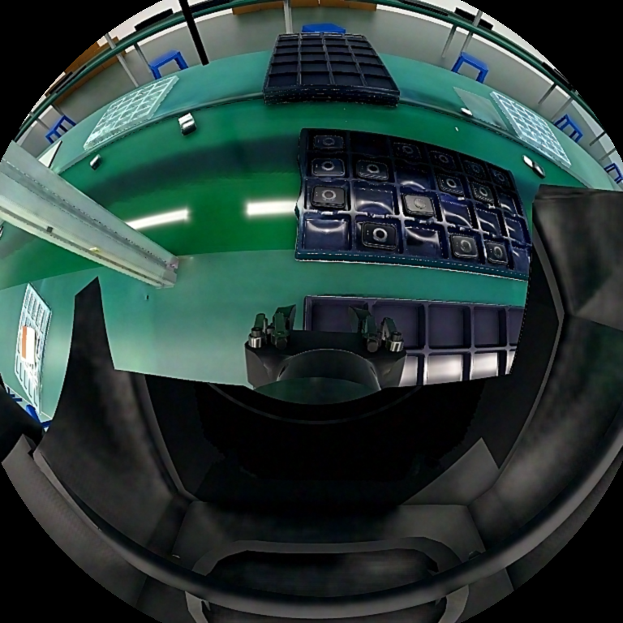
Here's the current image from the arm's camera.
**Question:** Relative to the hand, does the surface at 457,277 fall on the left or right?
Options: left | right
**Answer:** right

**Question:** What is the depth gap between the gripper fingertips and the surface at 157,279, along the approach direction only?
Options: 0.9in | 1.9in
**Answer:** 1.9in

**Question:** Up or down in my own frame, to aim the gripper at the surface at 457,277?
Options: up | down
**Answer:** up

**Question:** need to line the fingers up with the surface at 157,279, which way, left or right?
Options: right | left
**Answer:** left

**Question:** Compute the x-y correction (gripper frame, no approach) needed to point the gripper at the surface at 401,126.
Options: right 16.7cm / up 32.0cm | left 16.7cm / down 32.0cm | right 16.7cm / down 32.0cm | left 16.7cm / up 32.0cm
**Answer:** right 16.7cm / up 32.0cm

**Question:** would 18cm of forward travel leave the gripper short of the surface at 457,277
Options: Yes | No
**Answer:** No

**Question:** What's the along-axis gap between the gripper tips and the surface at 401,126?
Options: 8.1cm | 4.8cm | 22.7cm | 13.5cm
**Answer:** 22.7cm

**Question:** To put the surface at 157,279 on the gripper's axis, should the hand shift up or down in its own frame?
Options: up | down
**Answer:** up

